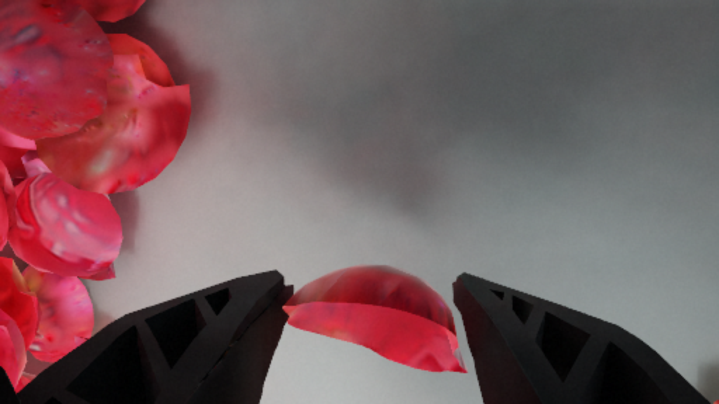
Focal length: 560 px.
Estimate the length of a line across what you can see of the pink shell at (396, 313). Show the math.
Real size ≈ 3.1 cm
Opposite edges: (306, 283), (456, 334)
Apparent size = √((456 − 306)² + (334 − 283)²) = 158 px
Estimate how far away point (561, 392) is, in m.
0.074
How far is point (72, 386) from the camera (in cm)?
7.6
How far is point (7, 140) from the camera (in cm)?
18.2
